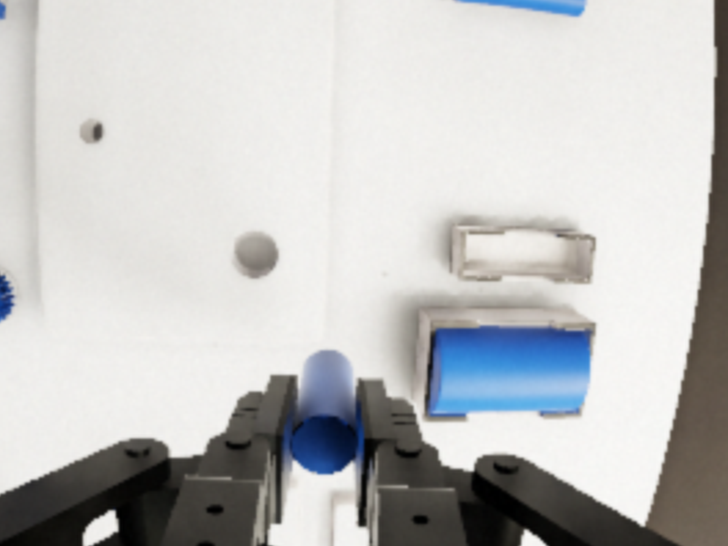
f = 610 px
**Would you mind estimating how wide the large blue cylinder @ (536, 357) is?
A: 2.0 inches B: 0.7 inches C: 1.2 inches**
C

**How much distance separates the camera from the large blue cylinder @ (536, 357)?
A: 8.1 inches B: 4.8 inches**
A

